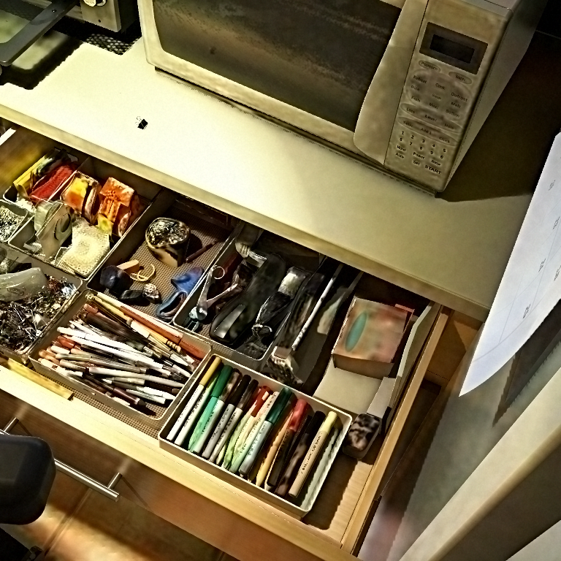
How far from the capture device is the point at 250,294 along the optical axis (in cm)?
107.2

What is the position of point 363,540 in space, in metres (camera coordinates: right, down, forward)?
(0.190, 0.594, 1.563)

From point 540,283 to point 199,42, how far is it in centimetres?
72.7

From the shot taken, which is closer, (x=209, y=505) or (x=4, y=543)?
(x=209, y=505)

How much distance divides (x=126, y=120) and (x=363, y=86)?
375 millimetres

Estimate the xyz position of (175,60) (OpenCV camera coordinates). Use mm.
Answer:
(-163, -341, 1061)

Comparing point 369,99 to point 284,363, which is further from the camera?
point 284,363

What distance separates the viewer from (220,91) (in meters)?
1.062

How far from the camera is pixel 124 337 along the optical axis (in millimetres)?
1028

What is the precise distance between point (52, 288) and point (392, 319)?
53.7 centimetres

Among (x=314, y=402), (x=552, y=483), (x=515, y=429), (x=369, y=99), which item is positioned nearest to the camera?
(x=552, y=483)

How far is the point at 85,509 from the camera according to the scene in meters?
1.618

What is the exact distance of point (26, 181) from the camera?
45.77 inches

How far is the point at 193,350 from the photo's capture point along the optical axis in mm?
1026

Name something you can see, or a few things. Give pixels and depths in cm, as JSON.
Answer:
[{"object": "dark stapler", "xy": [247, 313], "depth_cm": 106.2}, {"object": "translucent flat packet", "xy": [62, 220], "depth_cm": 112.3}, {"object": "small pinkish-orange box", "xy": [371, 356], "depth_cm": 97.7}]

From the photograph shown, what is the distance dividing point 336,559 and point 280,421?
25.6cm

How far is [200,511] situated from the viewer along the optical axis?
83.2 centimetres

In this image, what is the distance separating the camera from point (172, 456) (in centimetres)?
82.1
